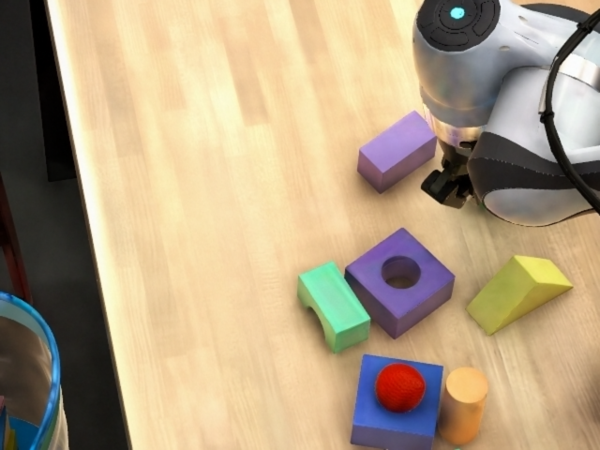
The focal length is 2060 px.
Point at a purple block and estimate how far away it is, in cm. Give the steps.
Location: (430, 282)
Opposite edges: (375, 245), (427, 316)
Size in pixels = √((427 − 375)² + (316 − 245)²) = 88 px
True size ≈ 8.4 cm
Depth = focal length × true size ÷ size in pixels = 2060 × 8.4 ÷ 88 = 196.6 cm
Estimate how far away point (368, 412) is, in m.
1.87
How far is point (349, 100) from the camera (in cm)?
212.3
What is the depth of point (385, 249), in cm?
197.4
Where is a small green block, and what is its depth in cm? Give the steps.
Location: (348, 329)
Opposite edges: (310, 270), (356, 344)
Size in pixels = √((356 − 310)² + (344 − 270)²) = 87 px
True size ≈ 8.3 cm
Depth = focal length × true size ÷ size in pixels = 2060 × 8.3 ÷ 87 = 196.5 cm
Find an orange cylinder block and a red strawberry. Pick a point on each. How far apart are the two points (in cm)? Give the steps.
Orange cylinder block: at (458, 426), depth ≈ 187.4 cm
Red strawberry: at (392, 396), depth ≈ 185.8 cm
Difference across the image ≈ 6.8 cm
Depth difference = 187.4 − 185.8 = 1.6 cm
Straight-line distance = √(difference across the image² + depth difference²) = √(6.8² + 1.6²) = 7.0 cm
